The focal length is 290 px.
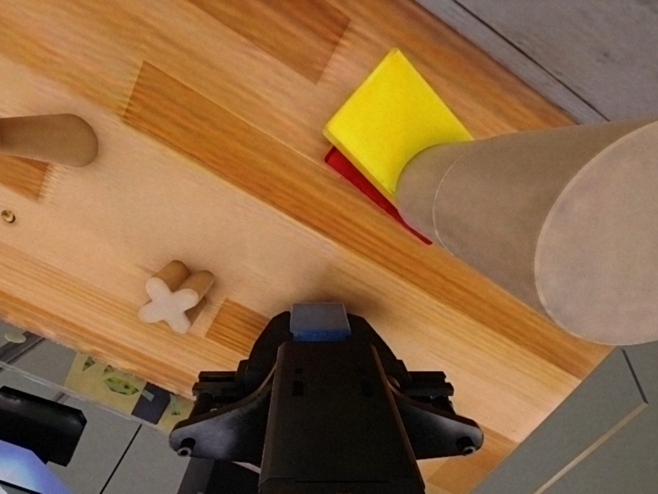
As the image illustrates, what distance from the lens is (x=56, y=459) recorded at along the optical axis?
8.42 inches

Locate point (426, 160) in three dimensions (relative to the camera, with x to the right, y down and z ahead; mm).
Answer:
(25, -23, 78)

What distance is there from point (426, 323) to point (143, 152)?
0.592 feet

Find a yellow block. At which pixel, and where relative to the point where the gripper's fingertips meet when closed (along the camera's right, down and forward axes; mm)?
(381, 116), offset (22, -84, -70)

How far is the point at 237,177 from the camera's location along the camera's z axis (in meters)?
0.144

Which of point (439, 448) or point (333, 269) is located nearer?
point (439, 448)

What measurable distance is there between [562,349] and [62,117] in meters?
0.297

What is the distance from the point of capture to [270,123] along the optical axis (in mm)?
138

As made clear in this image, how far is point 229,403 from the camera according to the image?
0.359 ft

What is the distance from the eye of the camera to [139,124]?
13.3cm

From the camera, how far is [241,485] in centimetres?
40.8

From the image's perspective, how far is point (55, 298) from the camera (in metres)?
0.155

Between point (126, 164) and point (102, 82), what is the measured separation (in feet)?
0.121

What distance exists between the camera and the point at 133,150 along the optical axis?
136 millimetres

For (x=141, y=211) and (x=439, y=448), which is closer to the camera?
(x=439, y=448)

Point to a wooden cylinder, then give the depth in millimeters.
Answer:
(419, 215), 75 millimeters

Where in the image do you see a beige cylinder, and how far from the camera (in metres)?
(575,235), 0.037 metres

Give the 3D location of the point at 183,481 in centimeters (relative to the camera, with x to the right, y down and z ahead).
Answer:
(-29.6, 47.0, 56.0)

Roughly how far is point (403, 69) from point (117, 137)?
0.134 m

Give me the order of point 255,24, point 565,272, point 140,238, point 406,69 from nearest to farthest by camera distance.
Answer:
point 565,272 → point 406,69 → point 255,24 → point 140,238
